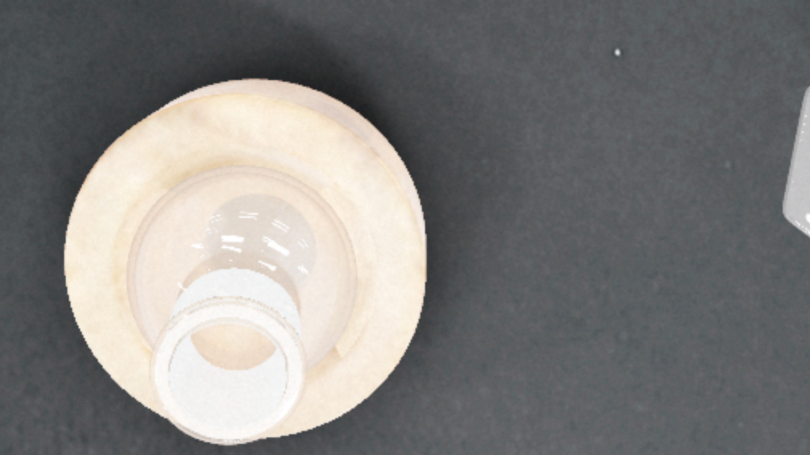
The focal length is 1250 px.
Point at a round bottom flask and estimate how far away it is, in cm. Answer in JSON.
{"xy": [267, 293], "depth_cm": 22.5}
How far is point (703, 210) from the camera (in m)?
0.307
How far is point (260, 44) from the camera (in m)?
0.290
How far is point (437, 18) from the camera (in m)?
0.291
